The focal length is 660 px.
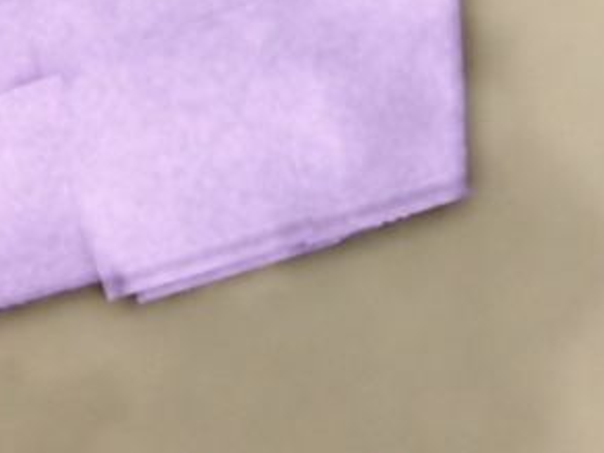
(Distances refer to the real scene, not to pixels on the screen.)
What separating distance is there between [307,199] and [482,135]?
6.6 centimetres

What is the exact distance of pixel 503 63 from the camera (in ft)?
0.719

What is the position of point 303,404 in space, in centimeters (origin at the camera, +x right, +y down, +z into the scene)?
(0.0, 6.7, 24.4)

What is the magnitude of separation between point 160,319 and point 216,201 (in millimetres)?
52

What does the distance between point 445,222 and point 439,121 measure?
0.037 metres

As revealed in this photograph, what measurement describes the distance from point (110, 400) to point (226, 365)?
0.050 meters

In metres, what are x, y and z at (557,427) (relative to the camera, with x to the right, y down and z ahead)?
(0.103, 0.081, 0.244)

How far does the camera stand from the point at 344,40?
0.210 metres

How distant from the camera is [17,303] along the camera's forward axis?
23.1 cm

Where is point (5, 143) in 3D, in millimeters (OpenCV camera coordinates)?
(-105, -29, 217)

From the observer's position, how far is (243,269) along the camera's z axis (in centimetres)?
23.1

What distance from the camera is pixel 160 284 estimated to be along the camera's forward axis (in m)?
0.228

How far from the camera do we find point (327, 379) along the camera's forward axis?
0.242 meters

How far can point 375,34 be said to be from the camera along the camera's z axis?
21.0cm

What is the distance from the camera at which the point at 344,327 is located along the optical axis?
238mm

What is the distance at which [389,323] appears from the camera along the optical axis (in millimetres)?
237
